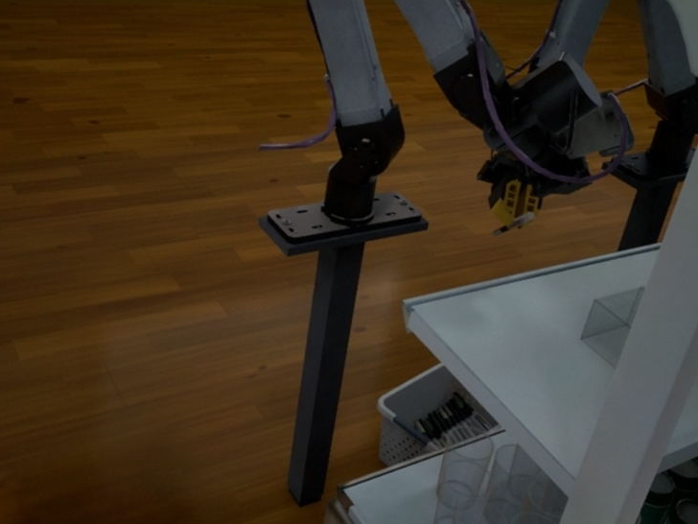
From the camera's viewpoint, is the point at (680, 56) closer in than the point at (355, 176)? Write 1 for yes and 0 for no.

0

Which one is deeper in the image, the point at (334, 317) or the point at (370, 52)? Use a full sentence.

Between the point at (370, 52) and the point at (334, 317), the more distant from the lens is the point at (334, 317).

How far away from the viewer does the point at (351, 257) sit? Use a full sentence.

Measured from the camera, the point at (351, 257) is 1123 mm away.

